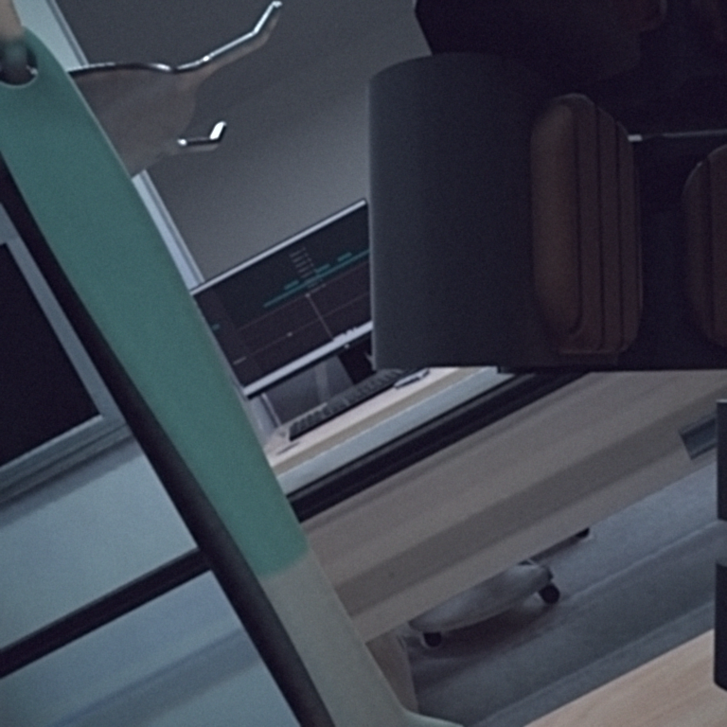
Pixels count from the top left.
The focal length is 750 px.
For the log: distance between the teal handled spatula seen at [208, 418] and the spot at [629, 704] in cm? I'd say 49 cm.
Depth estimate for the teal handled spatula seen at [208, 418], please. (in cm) Estimated at 13 cm.
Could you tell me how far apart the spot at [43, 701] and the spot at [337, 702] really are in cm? About 163 cm apart.
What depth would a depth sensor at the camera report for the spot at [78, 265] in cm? 12 cm.
